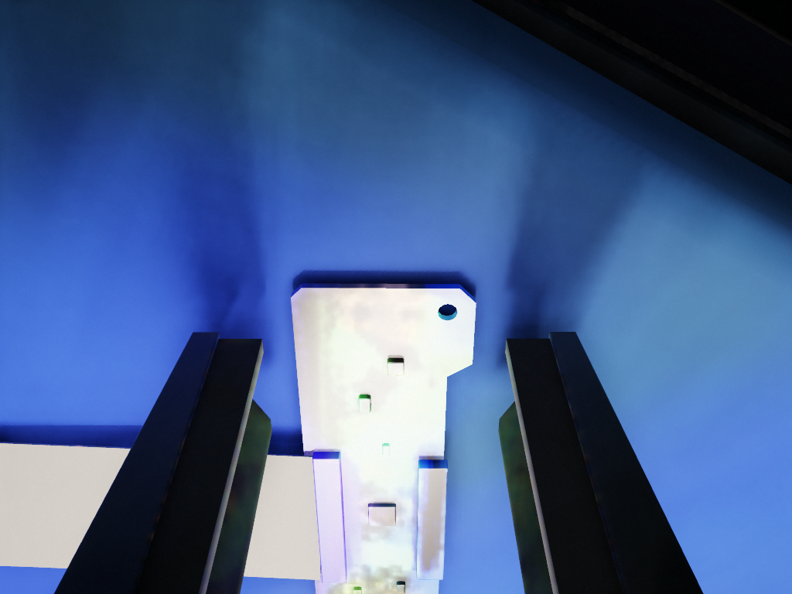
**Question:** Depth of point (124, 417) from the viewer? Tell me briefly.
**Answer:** Depth: 6.4 inches.

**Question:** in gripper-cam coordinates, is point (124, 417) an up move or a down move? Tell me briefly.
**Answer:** It's down.

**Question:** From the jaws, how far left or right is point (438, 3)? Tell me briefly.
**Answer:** It's 0.3 inches to the right.

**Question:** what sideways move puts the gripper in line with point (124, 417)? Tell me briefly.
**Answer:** Best guess: 2.1 inches to the left.

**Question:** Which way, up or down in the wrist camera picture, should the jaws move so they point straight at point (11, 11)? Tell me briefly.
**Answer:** The answer is up.

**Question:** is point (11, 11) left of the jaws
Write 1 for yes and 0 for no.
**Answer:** 1

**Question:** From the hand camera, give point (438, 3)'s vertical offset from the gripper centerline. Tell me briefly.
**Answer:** Just 2.4 inches up.

